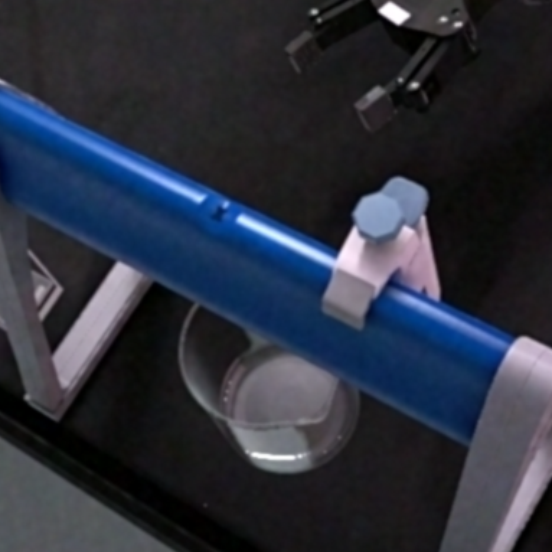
Seen from the camera, pixel (55, 219) lies at a depth of 542 mm.
The estimated depth of pixel (352, 451) from the camera is 699 mm.
Of pixel (483, 264) and pixel (25, 52), the shallower in depth is pixel (483, 264).
The camera's distance to pixel (188, 425) comes out to 720 mm.
The camera is separated from pixel (244, 3) by 842 mm.
The z-distance from the camera to pixel (398, 313) is 442 mm.
distance from pixel (352, 451) to pixel (398, 313) is roughly 274 mm
